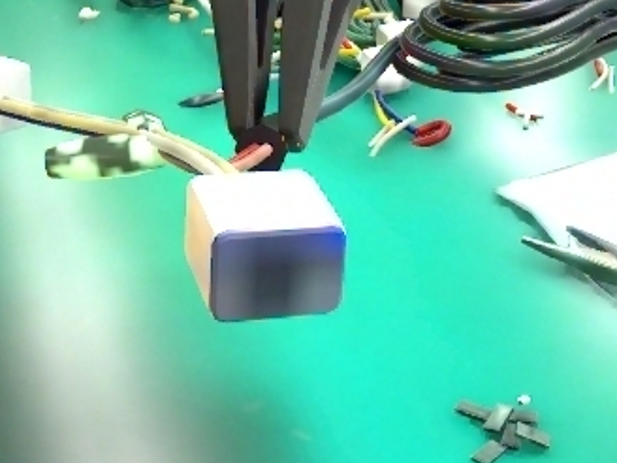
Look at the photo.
1. Depth check: which is nearer the camera, the point at (x=138, y=232) or the point at (x=111, y=100)? Format: JSON
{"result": "point at (x=138, y=232)"}
2. Depth check: which is nearer the camera, the point at (x=91, y=416) or the point at (x=350, y=196)? Format: JSON
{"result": "point at (x=91, y=416)"}
3. Depth check: which is nearer the camera, the point at (x=168, y=91) or the point at (x=27, y=398)? Format: JSON
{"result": "point at (x=27, y=398)"}
4. How far are the point at (x=27, y=398) and the point at (x=91, y=416) from each other, in inches? Format: JSON
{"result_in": 0.8}
5. Find the distance between the point at (x=268, y=119) and the camera. Report lengths in inches. Format: JSON
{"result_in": 11.1}
6. Between the point at (x=138, y=232) and the point at (x=168, y=91), what's the distance, in inches? Format: JSON
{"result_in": 4.8}
